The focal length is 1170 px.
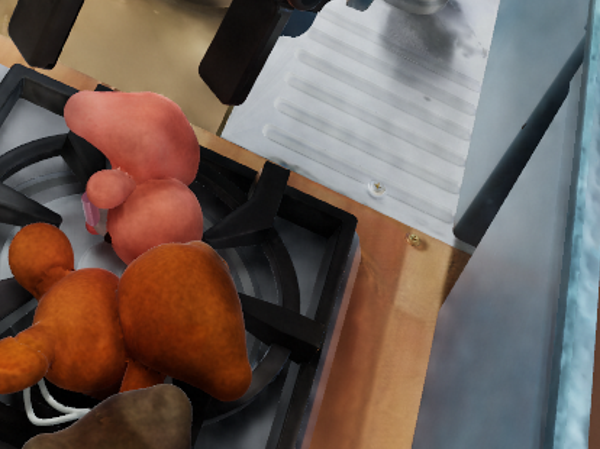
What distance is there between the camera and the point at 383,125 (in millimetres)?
508

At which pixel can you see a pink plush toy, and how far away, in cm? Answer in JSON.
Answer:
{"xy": [165, 168], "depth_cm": 36.4}

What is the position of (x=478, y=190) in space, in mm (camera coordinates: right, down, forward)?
(59, -11, 388)

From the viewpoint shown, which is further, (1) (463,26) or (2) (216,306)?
(1) (463,26)

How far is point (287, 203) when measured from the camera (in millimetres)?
423

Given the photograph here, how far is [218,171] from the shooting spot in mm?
420

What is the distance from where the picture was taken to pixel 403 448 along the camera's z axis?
0.402 meters

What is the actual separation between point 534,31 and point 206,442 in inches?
7.10

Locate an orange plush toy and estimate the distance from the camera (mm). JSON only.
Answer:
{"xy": [110, 339], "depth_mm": 320}

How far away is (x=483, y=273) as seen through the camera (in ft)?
1.102

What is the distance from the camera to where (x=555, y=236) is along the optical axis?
0.883 ft

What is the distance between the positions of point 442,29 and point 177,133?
0.238 metres

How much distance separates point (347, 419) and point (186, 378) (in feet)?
0.323

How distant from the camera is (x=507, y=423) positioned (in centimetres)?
25.4

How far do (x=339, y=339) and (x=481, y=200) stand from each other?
0.076 meters

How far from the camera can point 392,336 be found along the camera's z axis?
0.432m

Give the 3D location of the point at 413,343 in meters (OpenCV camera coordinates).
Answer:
(0.042, 0.044, 0.434)

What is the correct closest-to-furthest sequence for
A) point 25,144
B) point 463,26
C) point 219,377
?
point 219,377 < point 25,144 < point 463,26

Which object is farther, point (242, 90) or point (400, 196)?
point (400, 196)
